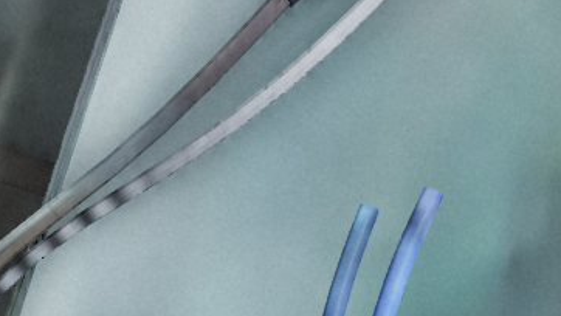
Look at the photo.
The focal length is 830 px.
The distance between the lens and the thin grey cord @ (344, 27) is 18 centimetres.
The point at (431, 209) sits 9 centimetres from the camera.
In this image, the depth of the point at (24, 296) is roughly 18 centimetres.
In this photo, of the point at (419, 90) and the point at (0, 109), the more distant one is the point at (0, 109).
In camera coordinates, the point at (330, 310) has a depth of 9 centimetres.
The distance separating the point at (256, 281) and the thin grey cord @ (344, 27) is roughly 6 centimetres.
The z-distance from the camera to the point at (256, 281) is 20 centimetres.
